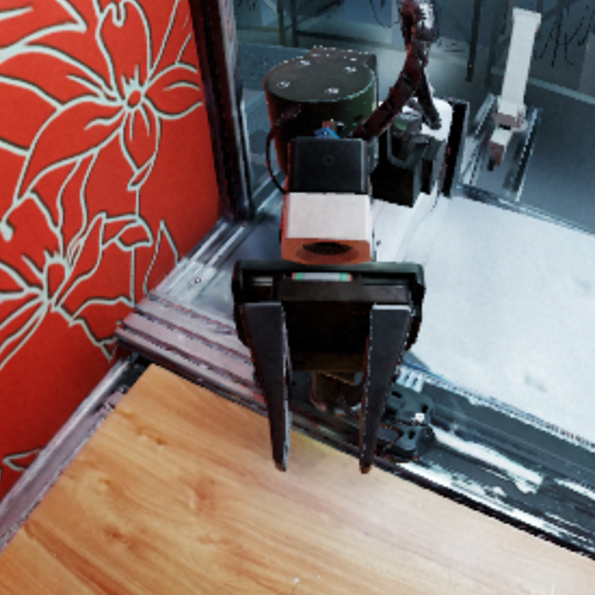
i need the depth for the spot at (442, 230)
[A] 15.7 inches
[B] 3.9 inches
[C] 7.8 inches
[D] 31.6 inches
D
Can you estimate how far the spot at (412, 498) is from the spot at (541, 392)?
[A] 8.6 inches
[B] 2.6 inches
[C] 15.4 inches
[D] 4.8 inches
A
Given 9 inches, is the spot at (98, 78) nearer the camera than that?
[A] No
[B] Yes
A
